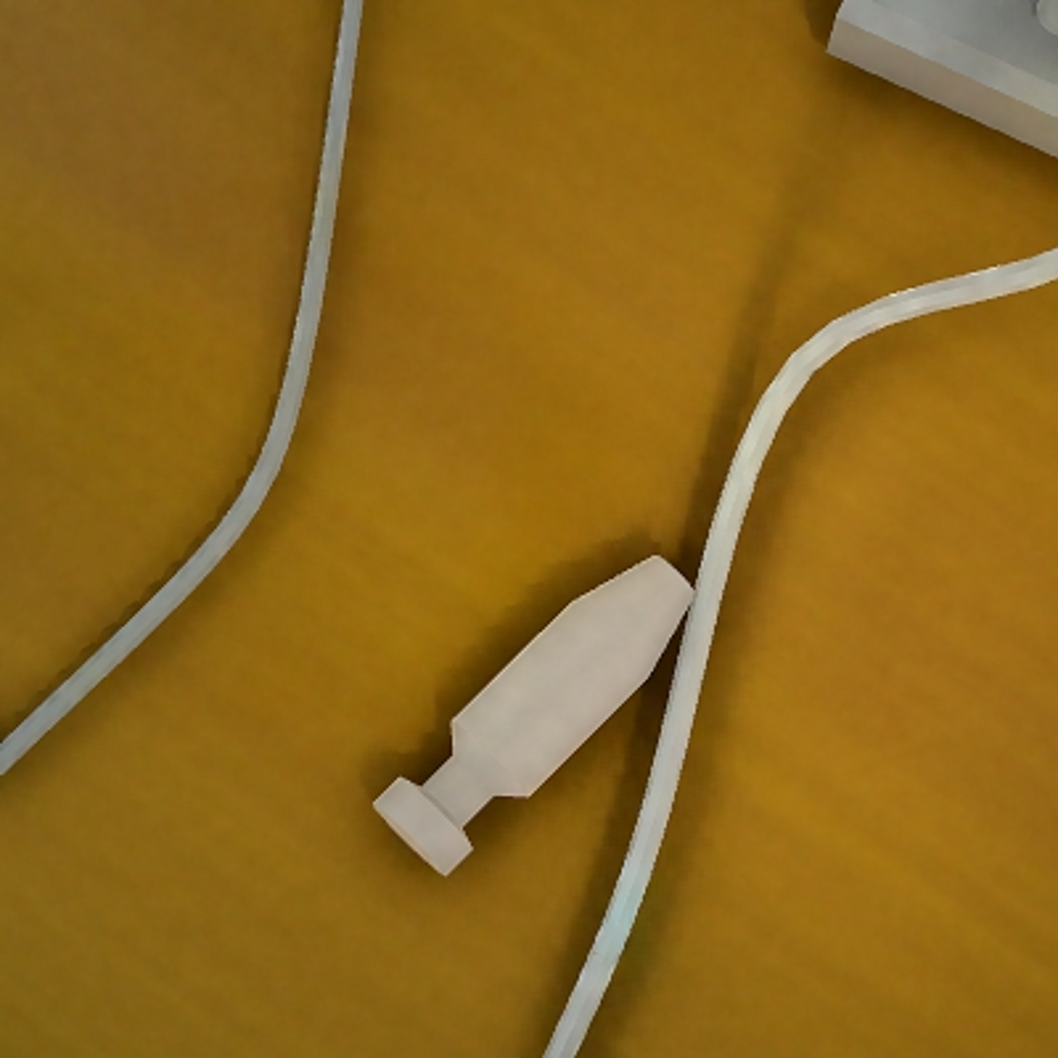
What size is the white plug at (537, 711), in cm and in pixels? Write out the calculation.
Physical span: about 6.7 cm
Opposite edges: (407, 842), (678, 571)
Apparent span = sqrt((678 - 407)^2 + (842 - 571)^2) = 383 px
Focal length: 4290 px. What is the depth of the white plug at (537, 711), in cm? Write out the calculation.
Distance from the camera = focal length * physical span / apparent span = 4290 * 6.7 / 383 = 75.0 cm
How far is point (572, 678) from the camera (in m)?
0.74
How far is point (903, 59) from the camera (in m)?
0.77
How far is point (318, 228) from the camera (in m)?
0.77
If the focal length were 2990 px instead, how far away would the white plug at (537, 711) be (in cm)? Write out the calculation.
Distance from the camera = focal length * physical span / apparent span = 2990 * 6.7 / 383 = 52.3 cm
